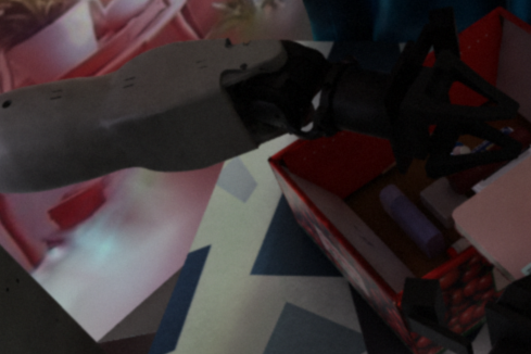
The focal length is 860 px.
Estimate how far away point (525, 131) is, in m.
0.881
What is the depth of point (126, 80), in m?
0.800
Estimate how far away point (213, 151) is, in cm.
80.6
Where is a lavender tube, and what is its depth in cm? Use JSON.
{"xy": [427, 240], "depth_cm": 84.5}
